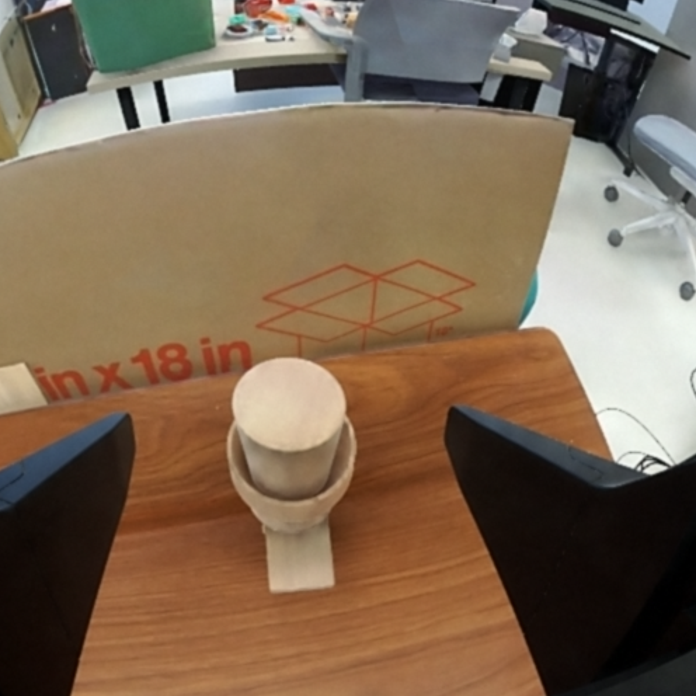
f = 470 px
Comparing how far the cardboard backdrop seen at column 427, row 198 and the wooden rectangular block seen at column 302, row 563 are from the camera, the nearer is the wooden rectangular block.
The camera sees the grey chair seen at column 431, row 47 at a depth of 40.1 in.
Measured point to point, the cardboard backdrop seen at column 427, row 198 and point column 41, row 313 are 9.9 in apart.
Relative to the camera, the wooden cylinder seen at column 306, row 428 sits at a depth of 4.8 in.
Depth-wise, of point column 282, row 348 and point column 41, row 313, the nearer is point column 41, row 313.
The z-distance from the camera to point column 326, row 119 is 9.0 in.
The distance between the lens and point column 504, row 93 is 62.5 in.
